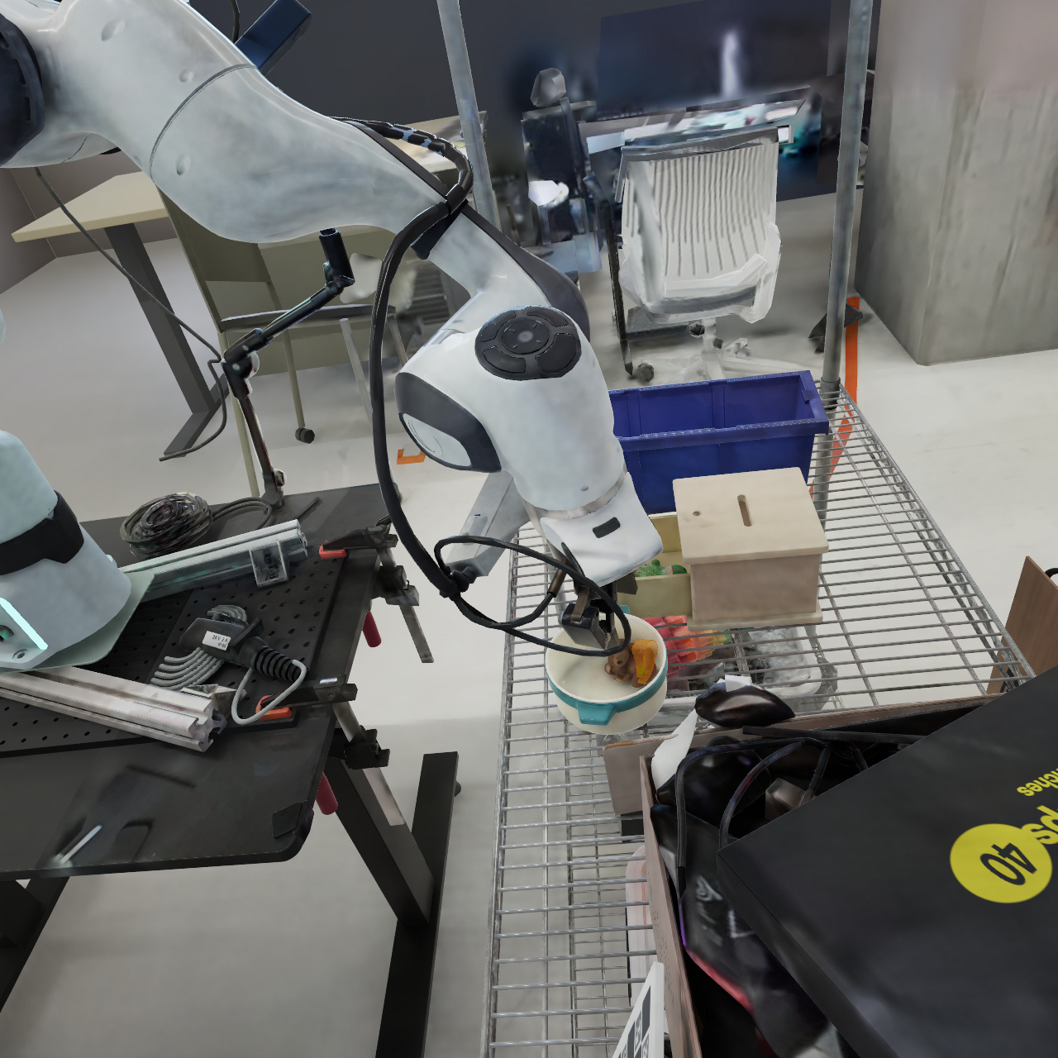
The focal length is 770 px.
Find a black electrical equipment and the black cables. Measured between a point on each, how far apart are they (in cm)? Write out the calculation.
Black electrical equipment: at (245, 647), depth: about 87.0 cm
Black cables: at (893, 741), depth: about 50.8 cm
Offset across the image: about 55.8 cm
Depth offset = 87.0 - 50.8 = 36.2 cm
Distance = sqrt(offset across the image^2 + depth offset^2) = sqrt(55.8^2 + 36.2^2) = 66.5 cm
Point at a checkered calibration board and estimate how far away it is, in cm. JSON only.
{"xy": [645, 1019], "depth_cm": 40.8}
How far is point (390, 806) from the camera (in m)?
0.926
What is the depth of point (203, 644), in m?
0.894
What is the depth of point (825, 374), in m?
1.247
